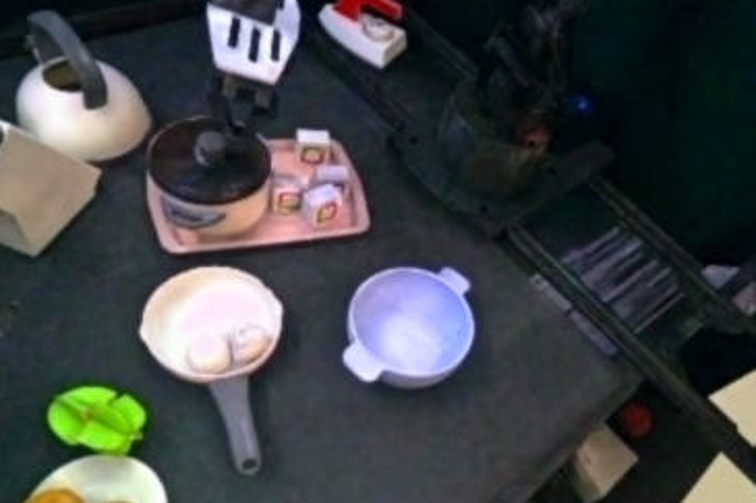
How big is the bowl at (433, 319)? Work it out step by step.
Real span ≈ 12.3 cm
Edges: (348, 328), (473, 328)
Apparent span = 473 - 348 = 125 px
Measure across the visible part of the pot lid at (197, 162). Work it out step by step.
Real span ≈ 12.0 cm
Edges: (145, 162), (274, 162)
Apparent span = 274 - 145 = 129 px
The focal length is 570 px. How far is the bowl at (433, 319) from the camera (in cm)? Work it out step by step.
Depth = focal length × real span / apparent span = 570 × 12.3 / 125 = 56.1 cm
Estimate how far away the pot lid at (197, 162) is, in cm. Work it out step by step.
Depth = focal length × real span / apparent span = 570 × 12.0 / 129 = 53.0 cm
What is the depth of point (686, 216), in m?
0.77
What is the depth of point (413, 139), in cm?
71.0
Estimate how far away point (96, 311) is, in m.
0.53
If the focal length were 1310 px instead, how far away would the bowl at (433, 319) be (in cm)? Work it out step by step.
Depth = focal length × real span / apparent span = 1310 × 12.3 / 125 = 128.9 cm
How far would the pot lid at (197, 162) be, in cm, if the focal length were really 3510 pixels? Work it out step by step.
Depth = focal length × real span / apparent span = 3510 × 12.0 / 129 = 326.5 cm
